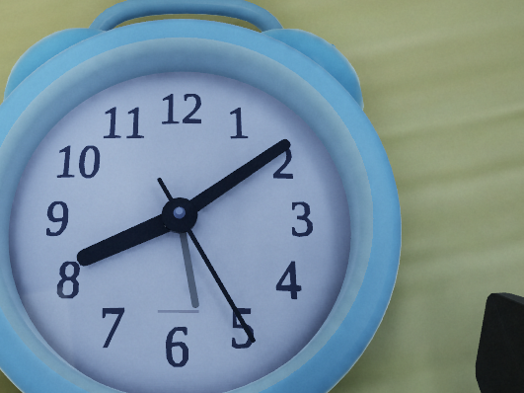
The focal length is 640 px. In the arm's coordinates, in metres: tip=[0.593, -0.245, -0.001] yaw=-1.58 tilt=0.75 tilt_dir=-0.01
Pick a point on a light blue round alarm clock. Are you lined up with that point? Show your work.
Light blue round alarm clock: at (175, 200)
Going straight down, the gripper lands at: (178, 357)
Error right in the image ≈ -0.001 m
Error up in the image ≈ 0.029 m
Image right, in the arm's axes = (cos(yaw), sin(yaw)) = (cos(-1.58), sin(-1.58)) = (-0.009, -1.000)
Image up, in the arm's axes = (-sin(yaw), cos(yaw)) = (1.000, -0.009)
Move = error right · image right + error up · image up = -0.001 · (-0.009, -1.000) + 0.029 · (1.000, -0.009) = (0.029, 0.001) m
Target = tip + move = (0.593, -0.245) + (0.029, 0.001) = (0.622, -0.244) m
Distance to move = √(0.029² + 0.001²) = 0.029 m
Lined up (within 0.02 m)? 0.029 ≥ 0.02, so no
